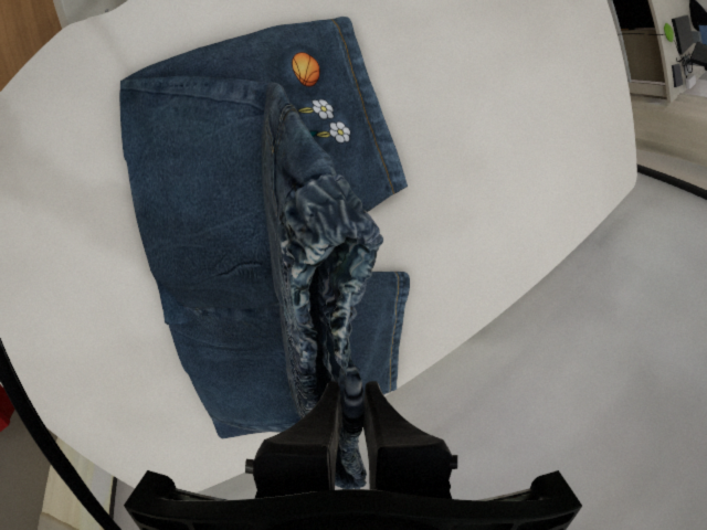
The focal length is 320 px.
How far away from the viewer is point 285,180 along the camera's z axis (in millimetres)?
146

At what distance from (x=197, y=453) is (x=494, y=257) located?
0.52 meters

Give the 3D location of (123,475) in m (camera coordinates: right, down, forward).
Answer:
(-0.382, 0.349, 0.346)

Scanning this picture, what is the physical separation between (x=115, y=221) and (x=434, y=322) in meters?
0.40

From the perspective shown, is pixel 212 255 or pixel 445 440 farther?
pixel 445 440

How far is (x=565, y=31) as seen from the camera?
31.6 centimetres

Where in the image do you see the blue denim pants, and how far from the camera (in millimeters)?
[250, 209], 224 millimeters

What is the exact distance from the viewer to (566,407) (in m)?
0.33

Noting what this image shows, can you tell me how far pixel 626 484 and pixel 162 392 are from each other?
576 millimetres

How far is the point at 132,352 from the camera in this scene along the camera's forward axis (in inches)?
11.41

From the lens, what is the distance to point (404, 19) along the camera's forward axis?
0.840 feet

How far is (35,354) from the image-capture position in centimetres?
24.0

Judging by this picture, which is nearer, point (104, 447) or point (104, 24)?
point (104, 24)

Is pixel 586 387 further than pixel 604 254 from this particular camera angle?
No

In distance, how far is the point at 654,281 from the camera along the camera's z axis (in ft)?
1.26

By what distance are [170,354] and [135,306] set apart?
70 millimetres

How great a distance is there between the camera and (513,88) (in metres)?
0.33

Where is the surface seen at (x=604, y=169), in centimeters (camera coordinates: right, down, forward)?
(47.7, -18.1, 45.1)
